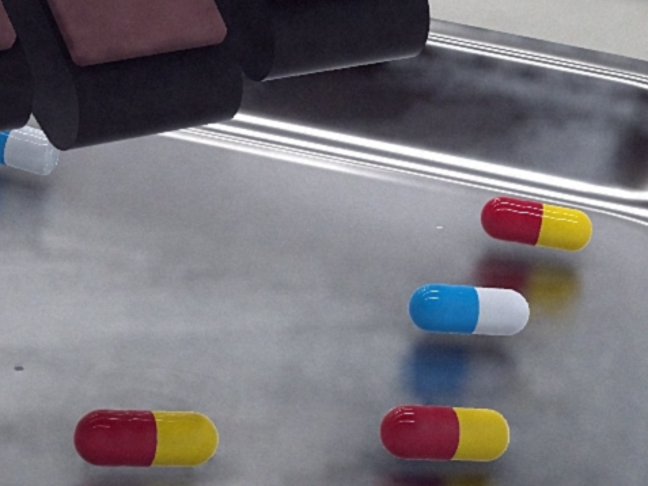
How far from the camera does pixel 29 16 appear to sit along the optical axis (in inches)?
15.21

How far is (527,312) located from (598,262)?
0.161 feet

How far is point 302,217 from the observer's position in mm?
476

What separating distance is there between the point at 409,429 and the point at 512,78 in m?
0.146

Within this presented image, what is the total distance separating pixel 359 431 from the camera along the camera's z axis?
394 millimetres

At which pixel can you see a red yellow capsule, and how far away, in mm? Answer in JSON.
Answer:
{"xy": [106, 433], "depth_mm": 361}

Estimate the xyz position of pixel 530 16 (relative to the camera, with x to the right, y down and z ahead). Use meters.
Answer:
(0.047, -0.052, 0.634)

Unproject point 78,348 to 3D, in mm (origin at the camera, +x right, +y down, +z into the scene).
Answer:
(-36, 15, 405)

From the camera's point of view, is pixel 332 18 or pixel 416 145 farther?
pixel 416 145

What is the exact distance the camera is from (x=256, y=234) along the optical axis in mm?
464

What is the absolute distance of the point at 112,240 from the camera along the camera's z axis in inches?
17.68

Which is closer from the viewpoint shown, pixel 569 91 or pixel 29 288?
pixel 29 288

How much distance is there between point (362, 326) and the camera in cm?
43.3

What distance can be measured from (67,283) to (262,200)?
0.061 meters

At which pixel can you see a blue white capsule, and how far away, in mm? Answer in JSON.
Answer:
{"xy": [500, 319], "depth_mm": 432}

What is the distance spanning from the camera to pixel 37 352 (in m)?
0.401

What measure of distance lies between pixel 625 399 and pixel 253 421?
0.064 metres

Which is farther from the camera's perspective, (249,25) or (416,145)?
(416,145)

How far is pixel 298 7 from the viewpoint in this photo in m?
0.395
